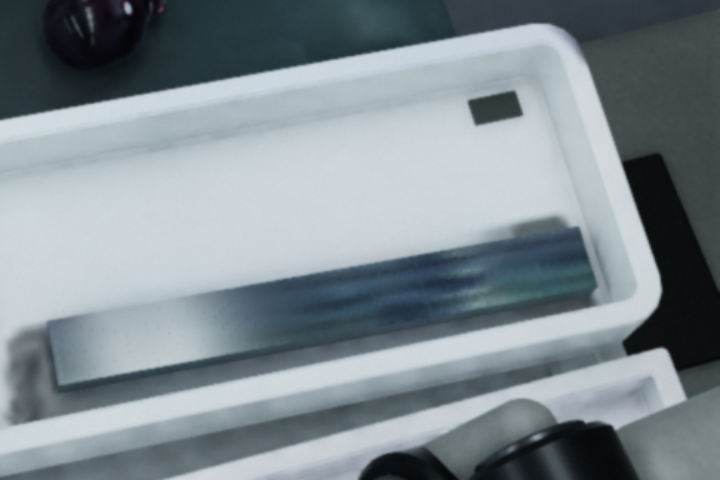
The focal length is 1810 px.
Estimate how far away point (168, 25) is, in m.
1.126
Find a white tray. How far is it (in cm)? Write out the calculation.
Pixel: (30, 217)
Opposite edges: (234, 77), (304, 412)
Apparent span = √((304 − 234)² + (412 − 77)²) = 342 px
Real span ≈ 17.8 cm
Distance from the camera = focal length × real span ÷ apparent span = 1810 × 17.8 ÷ 342 = 94.2 cm
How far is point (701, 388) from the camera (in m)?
1.616
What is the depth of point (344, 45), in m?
1.127
